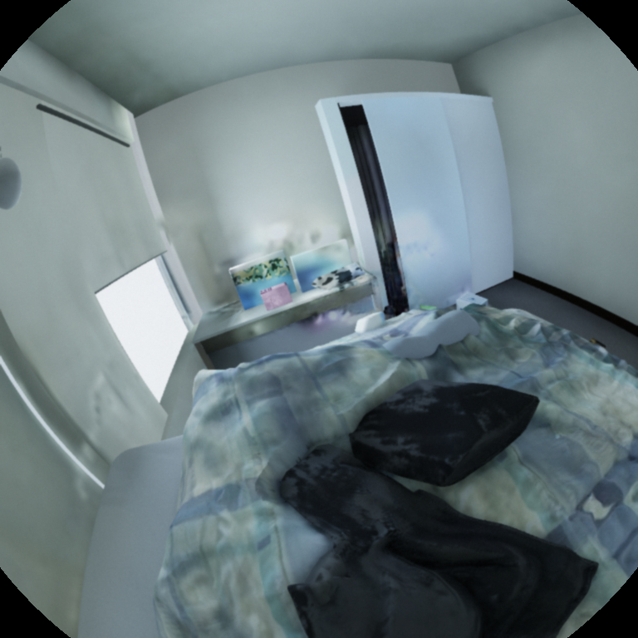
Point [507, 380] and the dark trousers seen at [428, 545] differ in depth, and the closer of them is the dark trousers seen at [428, 545].
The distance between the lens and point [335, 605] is 14.1 cm.
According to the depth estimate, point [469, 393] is 37.4 cm from the camera.
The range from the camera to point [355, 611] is 14.0 cm.
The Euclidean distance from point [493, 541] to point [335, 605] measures 22.7 cm.
